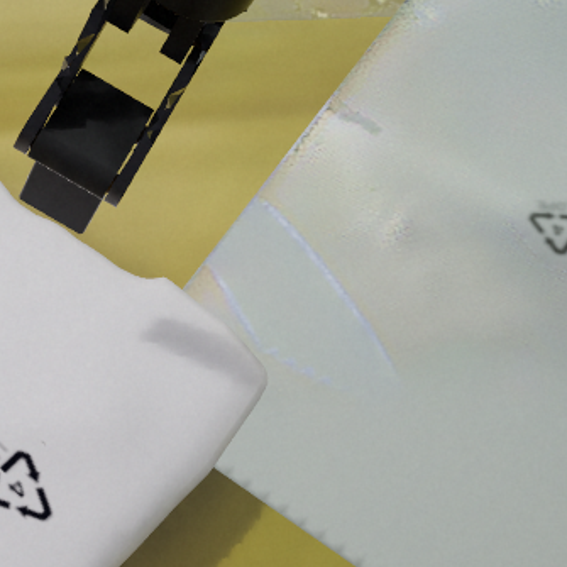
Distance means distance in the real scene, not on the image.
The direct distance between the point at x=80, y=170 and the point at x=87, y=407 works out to 109 mm.
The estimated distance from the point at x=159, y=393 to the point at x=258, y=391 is 35 mm.
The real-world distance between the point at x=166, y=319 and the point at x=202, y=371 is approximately 25 mm.
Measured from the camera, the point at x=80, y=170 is 444 mm away.
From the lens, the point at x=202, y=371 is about 548 mm away.
